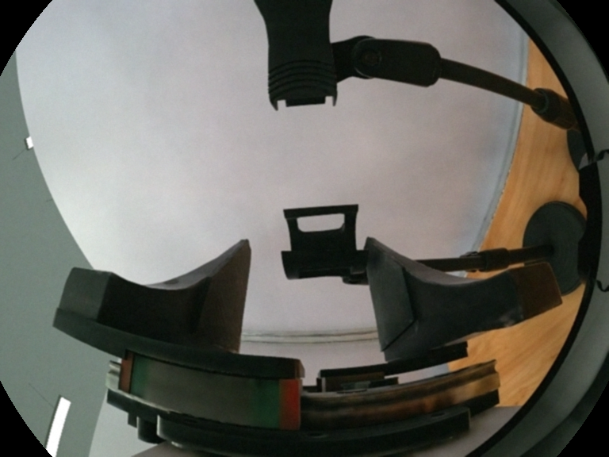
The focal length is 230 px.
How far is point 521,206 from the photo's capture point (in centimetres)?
23.3

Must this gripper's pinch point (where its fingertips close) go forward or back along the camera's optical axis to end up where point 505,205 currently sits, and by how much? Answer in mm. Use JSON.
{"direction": "forward", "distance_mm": 122}

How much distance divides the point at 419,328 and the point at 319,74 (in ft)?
0.338

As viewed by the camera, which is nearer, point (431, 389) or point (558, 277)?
point (431, 389)

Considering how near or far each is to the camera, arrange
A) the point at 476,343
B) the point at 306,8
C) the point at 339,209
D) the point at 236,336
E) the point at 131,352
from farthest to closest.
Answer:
1. the point at 476,343
2. the point at 339,209
3. the point at 236,336
4. the point at 306,8
5. the point at 131,352

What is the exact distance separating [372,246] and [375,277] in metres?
0.019

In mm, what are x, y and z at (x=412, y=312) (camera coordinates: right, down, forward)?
(43, 33, 82)

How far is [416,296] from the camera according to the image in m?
0.082

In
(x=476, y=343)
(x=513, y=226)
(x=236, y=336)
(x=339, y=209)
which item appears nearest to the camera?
(x=236, y=336)

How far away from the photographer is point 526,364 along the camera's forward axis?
18.3 cm

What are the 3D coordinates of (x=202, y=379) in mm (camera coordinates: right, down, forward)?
(-15, 23, 28)

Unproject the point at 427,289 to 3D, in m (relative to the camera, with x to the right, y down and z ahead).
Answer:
(0.044, 0.022, 0.074)

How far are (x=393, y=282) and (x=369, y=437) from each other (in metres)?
0.087

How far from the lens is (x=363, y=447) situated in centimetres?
2.1

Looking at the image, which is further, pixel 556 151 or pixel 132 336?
pixel 556 151

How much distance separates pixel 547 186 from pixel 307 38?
325 mm

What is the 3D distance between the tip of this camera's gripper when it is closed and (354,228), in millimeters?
32

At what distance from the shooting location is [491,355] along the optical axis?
0.270 metres

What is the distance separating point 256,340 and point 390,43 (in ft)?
2.016

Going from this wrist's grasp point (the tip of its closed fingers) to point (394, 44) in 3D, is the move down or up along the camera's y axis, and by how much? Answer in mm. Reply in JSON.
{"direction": "up", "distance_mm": 83}

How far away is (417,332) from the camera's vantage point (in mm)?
79

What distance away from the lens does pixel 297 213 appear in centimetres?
13.6

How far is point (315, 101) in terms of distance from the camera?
0.313 feet

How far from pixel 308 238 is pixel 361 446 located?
0.442 feet

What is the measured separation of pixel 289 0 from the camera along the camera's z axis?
61 millimetres

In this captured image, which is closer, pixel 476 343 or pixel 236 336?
pixel 236 336

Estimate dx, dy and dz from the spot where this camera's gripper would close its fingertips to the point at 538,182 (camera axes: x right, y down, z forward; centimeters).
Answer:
(30.6, -6.7, 4.7)
